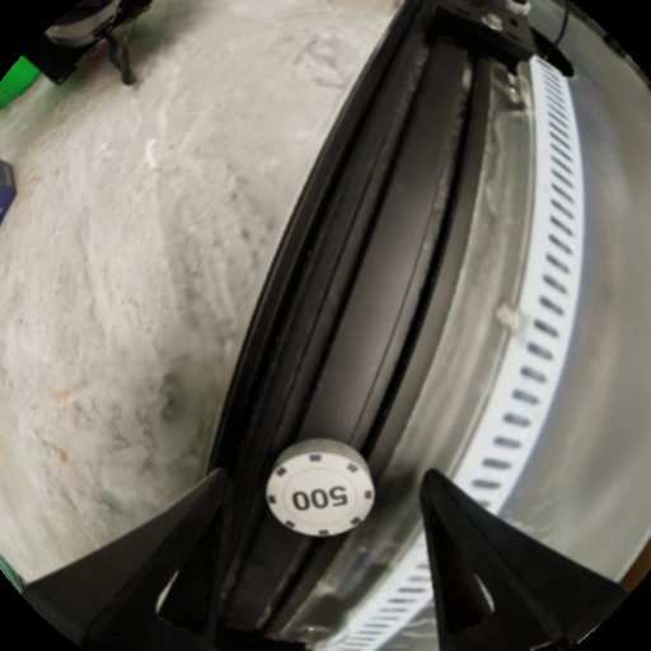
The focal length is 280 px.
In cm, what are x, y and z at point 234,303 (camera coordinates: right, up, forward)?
(-3.5, 0.9, 10.4)

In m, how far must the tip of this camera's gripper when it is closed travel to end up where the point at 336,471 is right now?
0.008

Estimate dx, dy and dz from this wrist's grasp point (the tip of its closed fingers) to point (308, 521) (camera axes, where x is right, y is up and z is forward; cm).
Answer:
(-0.7, -1.7, 0.1)

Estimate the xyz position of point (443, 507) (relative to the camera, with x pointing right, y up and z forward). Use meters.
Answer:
(0.035, -0.054, 0.066)

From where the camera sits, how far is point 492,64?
0.101 m

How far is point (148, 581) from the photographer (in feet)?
0.101

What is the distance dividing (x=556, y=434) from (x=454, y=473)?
61 mm

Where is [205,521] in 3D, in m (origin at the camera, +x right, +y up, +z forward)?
(-0.034, -0.056, 0.061)

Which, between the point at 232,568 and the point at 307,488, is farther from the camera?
the point at 232,568

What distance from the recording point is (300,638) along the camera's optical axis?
100mm

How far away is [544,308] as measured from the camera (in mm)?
100

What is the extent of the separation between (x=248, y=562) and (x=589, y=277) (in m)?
0.231

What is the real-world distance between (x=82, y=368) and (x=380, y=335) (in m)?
0.147

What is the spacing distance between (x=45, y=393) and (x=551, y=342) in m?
0.276

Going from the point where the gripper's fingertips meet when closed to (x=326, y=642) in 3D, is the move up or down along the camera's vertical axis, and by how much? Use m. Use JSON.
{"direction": "down", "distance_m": 0.154}

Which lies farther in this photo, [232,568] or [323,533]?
[232,568]

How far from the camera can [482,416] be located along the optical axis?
10.0cm

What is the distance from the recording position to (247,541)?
112 mm

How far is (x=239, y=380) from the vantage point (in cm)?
12.1

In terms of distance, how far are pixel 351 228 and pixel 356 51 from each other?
0.116 meters

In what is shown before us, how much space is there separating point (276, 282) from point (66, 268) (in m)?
0.122

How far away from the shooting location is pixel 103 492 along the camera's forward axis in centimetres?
10.5

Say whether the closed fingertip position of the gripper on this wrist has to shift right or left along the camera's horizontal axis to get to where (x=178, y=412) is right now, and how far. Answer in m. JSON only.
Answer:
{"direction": "left", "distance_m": 0.063}

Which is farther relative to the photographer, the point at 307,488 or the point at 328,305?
the point at 328,305

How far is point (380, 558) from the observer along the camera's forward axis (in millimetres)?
100
